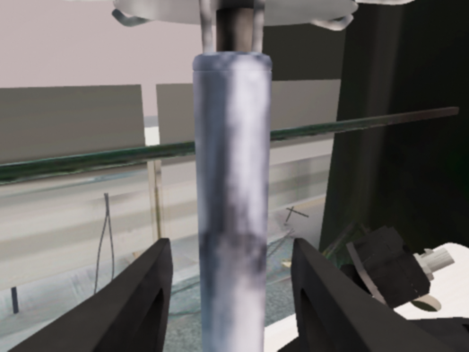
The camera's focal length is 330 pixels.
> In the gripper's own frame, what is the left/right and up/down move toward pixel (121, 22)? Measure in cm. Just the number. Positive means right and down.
-5.5, -5.8
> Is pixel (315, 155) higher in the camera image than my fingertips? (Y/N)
Y
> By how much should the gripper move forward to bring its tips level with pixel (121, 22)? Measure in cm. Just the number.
10.3
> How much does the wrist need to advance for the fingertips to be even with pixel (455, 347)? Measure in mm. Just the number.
26
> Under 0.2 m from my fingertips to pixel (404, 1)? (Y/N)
Y
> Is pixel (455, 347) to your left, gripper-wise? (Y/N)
N
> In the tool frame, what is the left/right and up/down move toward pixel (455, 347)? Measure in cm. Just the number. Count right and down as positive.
11.5, 8.8
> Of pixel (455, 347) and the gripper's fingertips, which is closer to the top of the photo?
the gripper's fingertips
